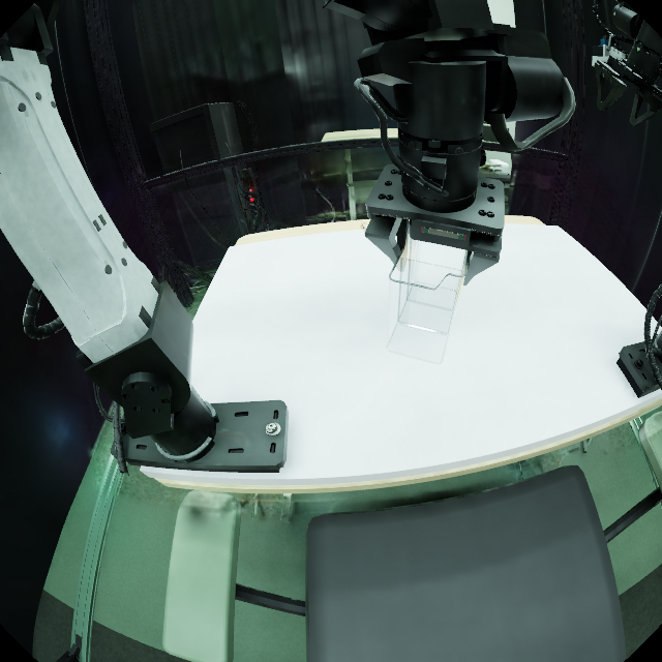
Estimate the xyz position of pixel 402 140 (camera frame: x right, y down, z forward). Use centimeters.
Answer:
(4.6, -12.1, 16.3)

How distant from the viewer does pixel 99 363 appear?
151 millimetres

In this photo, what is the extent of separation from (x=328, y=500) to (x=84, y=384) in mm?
1088

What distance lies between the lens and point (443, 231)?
0.646ft

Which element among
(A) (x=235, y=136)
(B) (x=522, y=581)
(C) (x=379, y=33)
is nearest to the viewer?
(C) (x=379, y=33)

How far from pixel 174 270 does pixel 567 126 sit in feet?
6.890

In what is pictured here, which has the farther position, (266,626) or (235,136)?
(235,136)

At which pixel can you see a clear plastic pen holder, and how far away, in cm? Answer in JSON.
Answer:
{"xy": [416, 277], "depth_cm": 27.3}

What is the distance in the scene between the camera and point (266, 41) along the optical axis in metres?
1.171

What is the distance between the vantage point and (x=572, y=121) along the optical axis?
0.826m

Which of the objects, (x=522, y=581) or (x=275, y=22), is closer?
(x=522, y=581)

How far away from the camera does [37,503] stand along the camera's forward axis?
60.4 cm

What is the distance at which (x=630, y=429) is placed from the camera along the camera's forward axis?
72.9cm

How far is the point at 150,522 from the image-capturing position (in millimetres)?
758

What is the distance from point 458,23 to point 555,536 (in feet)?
1.905

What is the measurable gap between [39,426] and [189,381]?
3.750 ft

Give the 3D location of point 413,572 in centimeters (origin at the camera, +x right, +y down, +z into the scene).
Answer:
(11.3, 33.3, 31.7)

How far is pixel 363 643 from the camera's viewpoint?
246 mm
